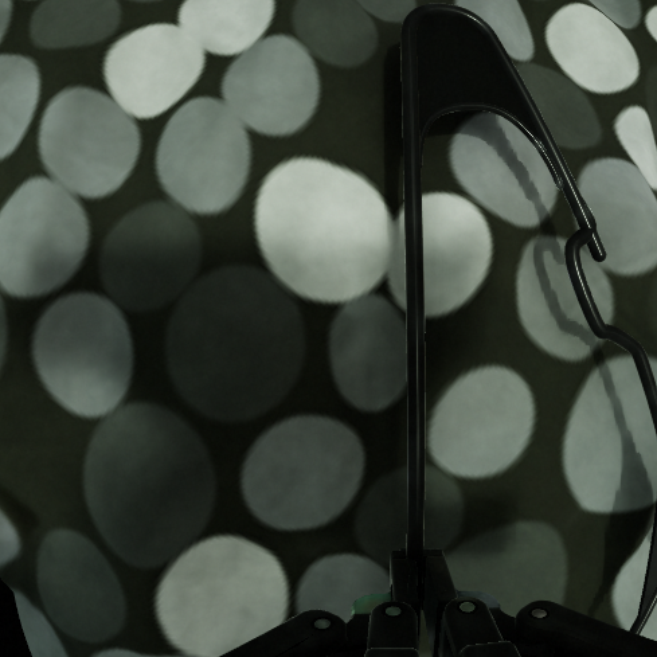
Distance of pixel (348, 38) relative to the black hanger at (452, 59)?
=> In the real scene, the black hanger at (452, 59) and pixel (348, 38) are separated by 1.8 inches, point to point.
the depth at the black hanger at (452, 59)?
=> Looking through the camera, the black hanger at (452, 59) is about 6.1 inches away.
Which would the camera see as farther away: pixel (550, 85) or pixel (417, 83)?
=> Between pixel (550, 85) and pixel (417, 83), the more distant from the lens is pixel (550, 85).
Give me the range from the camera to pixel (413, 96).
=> The distance from the camera to pixel (413, 96) is 5.9 inches.
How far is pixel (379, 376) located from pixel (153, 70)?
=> From pixel (379, 376) to pixel (153, 70) it is 5.8 inches.
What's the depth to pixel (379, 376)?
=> The z-distance from the camera to pixel (379, 376) is 7.1 inches.
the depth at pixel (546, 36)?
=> From where the picture was taken, pixel (546, 36) is about 8.5 inches away.
